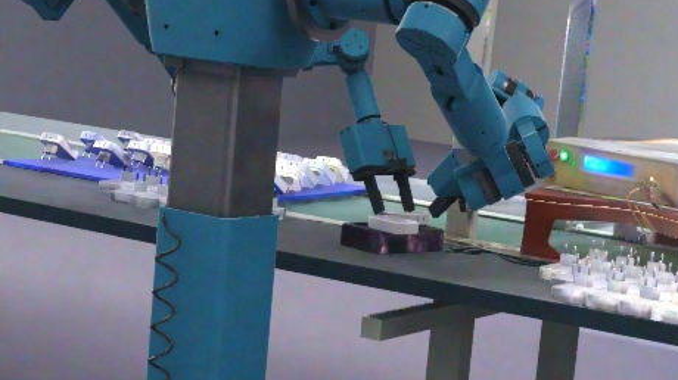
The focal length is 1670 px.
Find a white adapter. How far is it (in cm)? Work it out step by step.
Position in the image: (392, 223)
Edge pixels: (368, 224), (418, 224)
Apparent size = 418 − 368 = 50 px
Real size ≈ 9.2 cm
Distance from the camera = focal length × real size ÷ apparent size = 1670 × 9.2 ÷ 50 = 307.3 cm
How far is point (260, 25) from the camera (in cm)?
244.7
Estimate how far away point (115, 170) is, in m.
3.73
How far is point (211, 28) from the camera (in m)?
2.47
